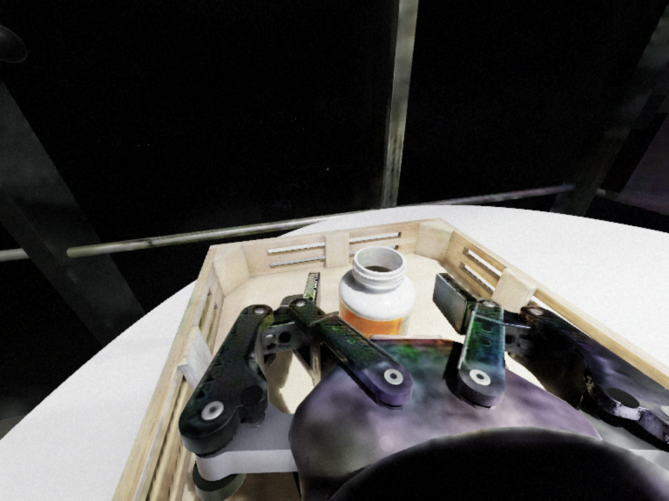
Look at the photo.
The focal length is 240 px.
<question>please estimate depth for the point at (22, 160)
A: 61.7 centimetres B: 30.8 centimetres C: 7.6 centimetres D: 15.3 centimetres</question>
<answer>A: 61.7 centimetres</answer>
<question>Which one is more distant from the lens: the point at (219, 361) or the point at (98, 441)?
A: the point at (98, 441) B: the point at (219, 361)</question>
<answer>A: the point at (98, 441)</answer>
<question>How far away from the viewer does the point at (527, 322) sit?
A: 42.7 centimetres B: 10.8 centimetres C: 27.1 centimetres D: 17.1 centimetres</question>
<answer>B: 10.8 centimetres</answer>
